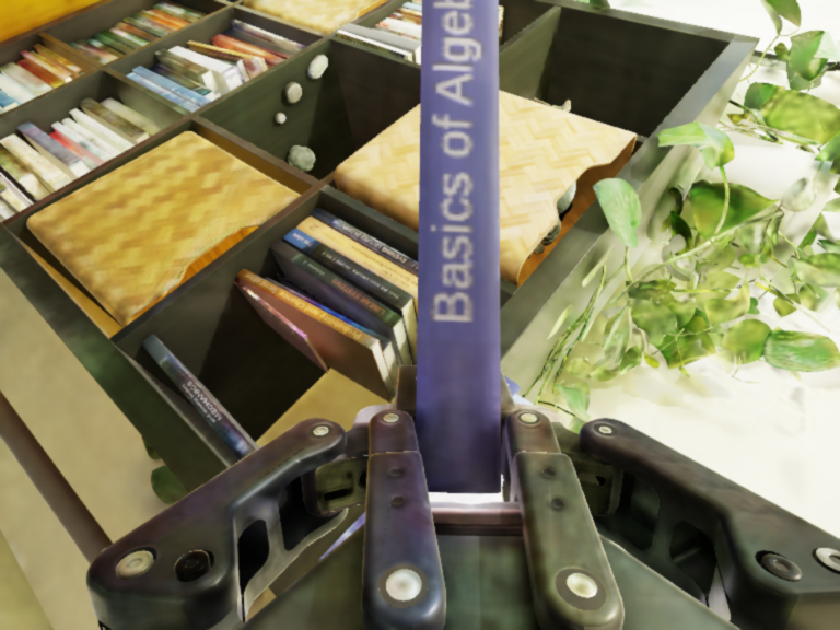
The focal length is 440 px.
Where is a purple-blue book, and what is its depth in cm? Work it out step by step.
Position in the image: (469, 171)
Endpoints: (419, 247), (499, 247)
Size in pixels = 499 - 419 = 80 px
Real size ≈ 2.4 cm
Depth = focal length · real size / size in pixels = 440 · 2.4 / 80 = 13.2 cm
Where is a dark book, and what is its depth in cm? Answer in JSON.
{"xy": [363, 311], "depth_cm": 56.8}
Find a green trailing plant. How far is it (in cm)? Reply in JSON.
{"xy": [763, 193], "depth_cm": 70.2}
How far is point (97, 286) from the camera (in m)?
0.587
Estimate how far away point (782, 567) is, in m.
0.073
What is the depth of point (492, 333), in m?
0.130
